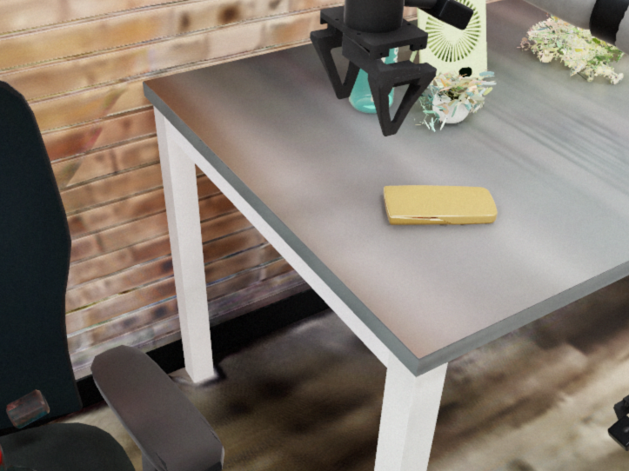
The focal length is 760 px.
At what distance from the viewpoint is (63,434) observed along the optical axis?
1100mm

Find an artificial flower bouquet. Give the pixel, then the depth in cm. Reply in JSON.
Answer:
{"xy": [580, 45], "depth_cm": 142.5}

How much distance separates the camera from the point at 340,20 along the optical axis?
2.425 ft

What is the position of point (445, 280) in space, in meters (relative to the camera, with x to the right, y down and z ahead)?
(0.165, 0.056, 0.950)

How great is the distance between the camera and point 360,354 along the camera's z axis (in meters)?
1.89

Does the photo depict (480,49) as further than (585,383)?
No

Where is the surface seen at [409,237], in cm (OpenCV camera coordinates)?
(12.8, 0.3, 102.0)

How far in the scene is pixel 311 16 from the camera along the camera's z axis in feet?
5.00

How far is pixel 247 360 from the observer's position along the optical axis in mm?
1865

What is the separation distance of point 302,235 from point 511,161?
0.38 m

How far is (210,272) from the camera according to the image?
1.73 m

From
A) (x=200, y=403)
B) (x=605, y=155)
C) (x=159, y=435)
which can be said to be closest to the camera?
(x=159, y=435)

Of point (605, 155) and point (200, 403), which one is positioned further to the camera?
point (200, 403)

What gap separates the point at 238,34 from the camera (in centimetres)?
145.4

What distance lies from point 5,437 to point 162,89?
0.64 m

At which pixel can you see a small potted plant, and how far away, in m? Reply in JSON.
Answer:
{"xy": [458, 96], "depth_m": 1.272}

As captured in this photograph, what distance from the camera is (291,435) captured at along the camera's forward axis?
5.526ft

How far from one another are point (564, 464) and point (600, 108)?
2.584ft

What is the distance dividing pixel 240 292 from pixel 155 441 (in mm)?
1051
